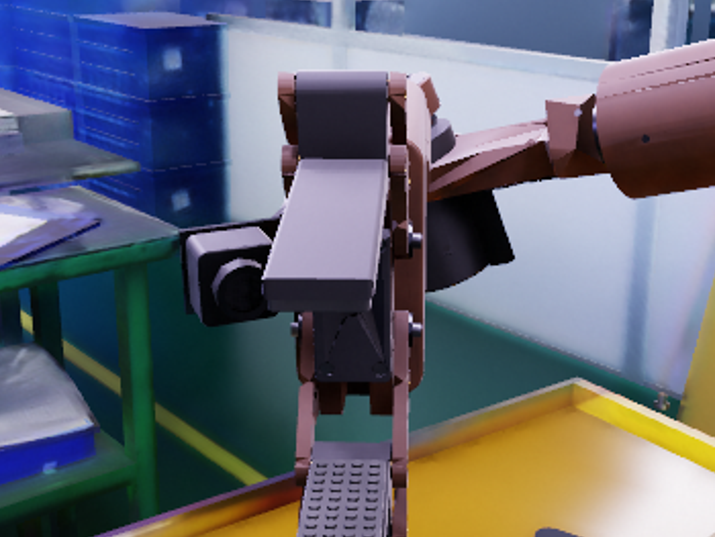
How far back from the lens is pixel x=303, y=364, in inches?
That's 12.6 in.
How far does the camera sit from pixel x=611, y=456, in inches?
36.8 in or so.
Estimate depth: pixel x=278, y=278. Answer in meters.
0.214 m from the camera.
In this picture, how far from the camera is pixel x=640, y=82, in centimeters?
Approximately 44.3 cm.
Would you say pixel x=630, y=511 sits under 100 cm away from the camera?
Yes
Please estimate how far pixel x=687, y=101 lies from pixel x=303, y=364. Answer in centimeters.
It's about 20.3 cm.
